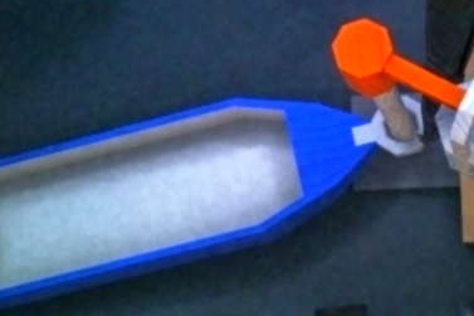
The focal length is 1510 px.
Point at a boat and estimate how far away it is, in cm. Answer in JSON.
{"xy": [167, 217], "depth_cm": 69.8}
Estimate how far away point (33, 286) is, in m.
0.674
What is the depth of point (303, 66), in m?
0.710
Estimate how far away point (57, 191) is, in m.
0.711
